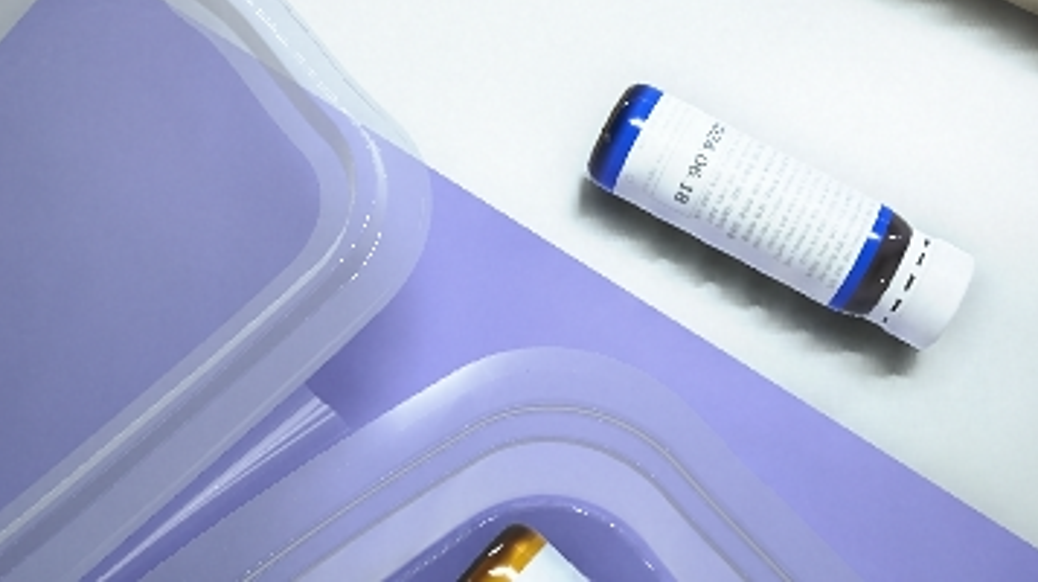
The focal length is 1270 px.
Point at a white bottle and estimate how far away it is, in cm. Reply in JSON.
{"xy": [673, 138], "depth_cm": 25.6}
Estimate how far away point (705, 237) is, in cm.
26.1
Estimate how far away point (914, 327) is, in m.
0.251
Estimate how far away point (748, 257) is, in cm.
25.9
